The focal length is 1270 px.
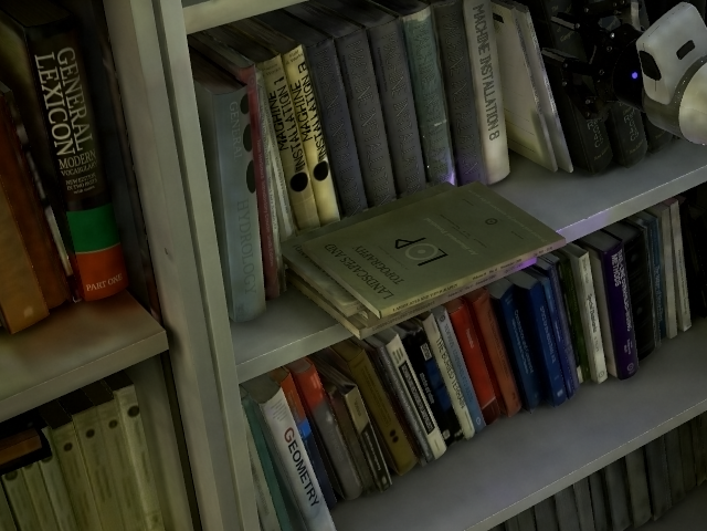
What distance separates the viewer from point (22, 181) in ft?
4.017

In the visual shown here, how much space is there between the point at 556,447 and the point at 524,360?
0.419 ft

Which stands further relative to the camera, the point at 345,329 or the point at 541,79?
the point at 541,79

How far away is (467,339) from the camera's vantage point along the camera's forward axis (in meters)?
1.705

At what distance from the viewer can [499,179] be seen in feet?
5.258

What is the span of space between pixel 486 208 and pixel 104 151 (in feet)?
1.471

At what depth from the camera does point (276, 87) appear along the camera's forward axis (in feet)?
4.452

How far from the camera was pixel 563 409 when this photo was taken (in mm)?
1832

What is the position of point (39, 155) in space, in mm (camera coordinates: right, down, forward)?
(-312, -109, 1259)

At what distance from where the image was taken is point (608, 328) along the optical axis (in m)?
1.825

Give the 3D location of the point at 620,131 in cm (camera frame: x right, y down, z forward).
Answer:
(32.7, -16.5, 156.9)

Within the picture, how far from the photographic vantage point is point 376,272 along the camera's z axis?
1348 millimetres

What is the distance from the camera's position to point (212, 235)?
118.1cm

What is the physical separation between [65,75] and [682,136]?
0.589 m

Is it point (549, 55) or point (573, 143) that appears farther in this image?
point (573, 143)

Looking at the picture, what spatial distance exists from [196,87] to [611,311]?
0.779m

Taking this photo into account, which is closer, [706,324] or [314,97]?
[314,97]

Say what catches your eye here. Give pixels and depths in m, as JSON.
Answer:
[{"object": "red book", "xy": [472, 358], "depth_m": 1.728}, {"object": "white book", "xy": [584, 268], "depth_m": 1.741}, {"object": "dark blue book", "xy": [510, 305], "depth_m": 1.714}, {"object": "grey-green volume", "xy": [422, 76], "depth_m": 1.456}]
